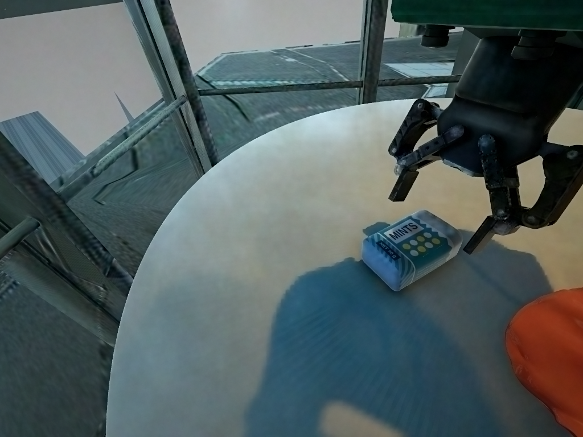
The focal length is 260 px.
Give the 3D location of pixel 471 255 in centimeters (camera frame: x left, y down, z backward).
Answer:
(-20.9, 4.3, -30.5)

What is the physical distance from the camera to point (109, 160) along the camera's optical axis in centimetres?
87.8

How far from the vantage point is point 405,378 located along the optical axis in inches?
8.72

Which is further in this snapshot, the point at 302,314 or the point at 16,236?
the point at 16,236

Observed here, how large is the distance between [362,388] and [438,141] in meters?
0.23

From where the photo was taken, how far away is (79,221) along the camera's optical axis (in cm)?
74.1

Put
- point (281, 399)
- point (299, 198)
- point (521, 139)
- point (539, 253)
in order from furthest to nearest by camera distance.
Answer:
point (299, 198)
point (539, 253)
point (281, 399)
point (521, 139)

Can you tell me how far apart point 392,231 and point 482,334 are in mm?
123

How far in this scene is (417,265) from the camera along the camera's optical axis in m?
0.26

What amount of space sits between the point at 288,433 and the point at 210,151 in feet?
4.78

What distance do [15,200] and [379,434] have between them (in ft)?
2.84

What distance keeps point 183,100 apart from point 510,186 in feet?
4.55

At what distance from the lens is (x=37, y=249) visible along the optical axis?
77.6 cm

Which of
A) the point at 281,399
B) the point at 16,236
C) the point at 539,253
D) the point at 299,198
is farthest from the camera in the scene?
the point at 16,236

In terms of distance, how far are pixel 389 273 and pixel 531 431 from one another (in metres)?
0.14

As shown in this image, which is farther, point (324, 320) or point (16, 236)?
point (16, 236)

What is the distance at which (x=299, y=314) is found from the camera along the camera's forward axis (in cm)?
27.3

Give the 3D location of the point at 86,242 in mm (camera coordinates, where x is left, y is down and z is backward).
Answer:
(596, 69, -763)

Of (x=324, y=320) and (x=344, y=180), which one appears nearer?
(x=324, y=320)

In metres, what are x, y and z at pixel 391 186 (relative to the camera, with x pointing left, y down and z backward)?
(-0.158, -0.051, -0.413)

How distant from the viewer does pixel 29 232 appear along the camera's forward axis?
0.66 m

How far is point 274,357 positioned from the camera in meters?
0.24

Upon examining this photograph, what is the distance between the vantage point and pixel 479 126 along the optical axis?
217 millimetres
